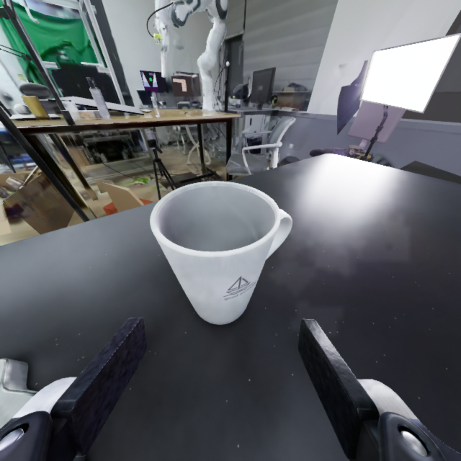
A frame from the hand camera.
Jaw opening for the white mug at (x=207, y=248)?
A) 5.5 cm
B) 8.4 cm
B
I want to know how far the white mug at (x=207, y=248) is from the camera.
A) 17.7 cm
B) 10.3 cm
A
